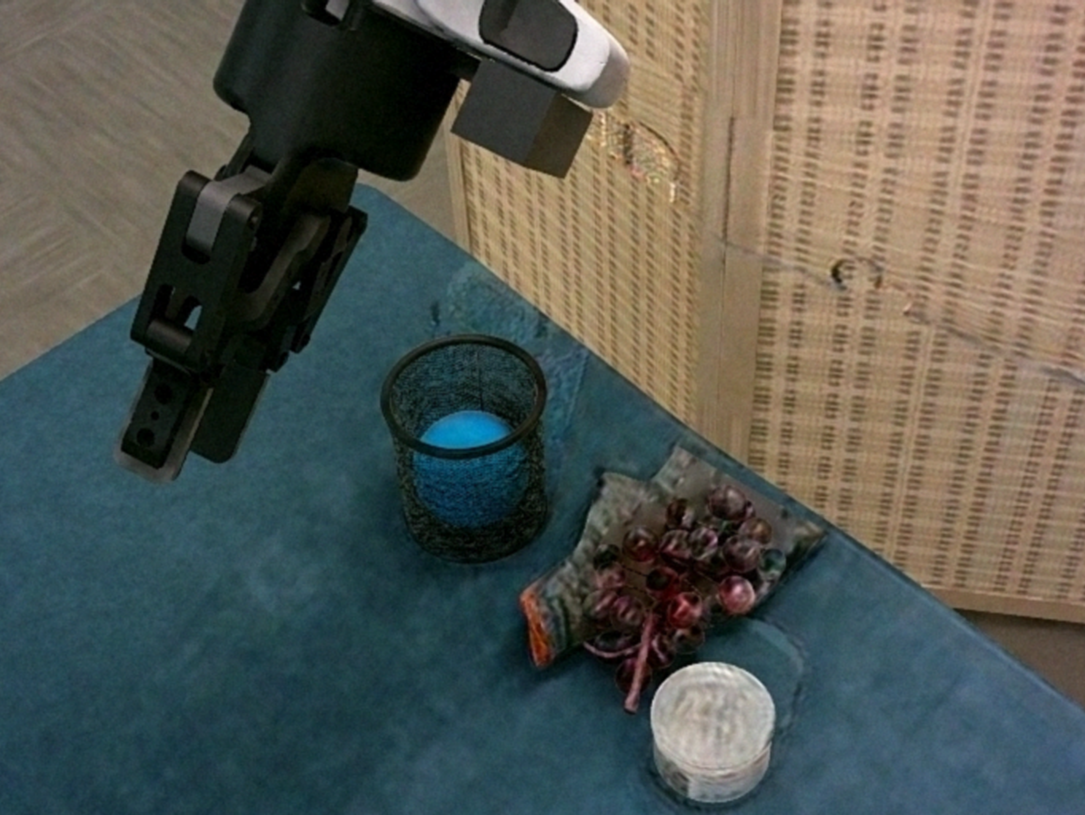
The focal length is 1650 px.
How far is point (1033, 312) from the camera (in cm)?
141.2
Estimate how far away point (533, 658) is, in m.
0.857
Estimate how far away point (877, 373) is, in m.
1.501
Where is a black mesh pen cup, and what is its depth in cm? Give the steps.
Position in the image: (530, 511)
Edges: (463, 334), (463, 563)
Apparent span = 563 − 334 = 229 px
Real span ≈ 12.6 cm
Distance = focal length × real span ÷ apparent span = 1650 × 12.6 ÷ 229 = 90.8 cm
